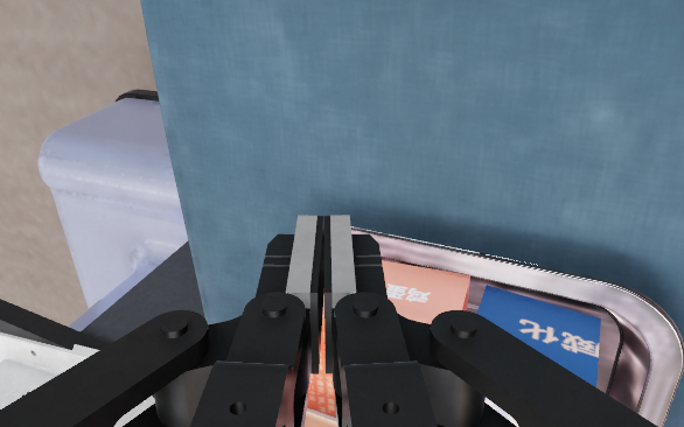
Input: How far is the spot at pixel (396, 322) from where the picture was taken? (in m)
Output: 0.113
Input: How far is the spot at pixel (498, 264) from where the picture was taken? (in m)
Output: 0.254
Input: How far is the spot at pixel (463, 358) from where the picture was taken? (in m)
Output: 0.104
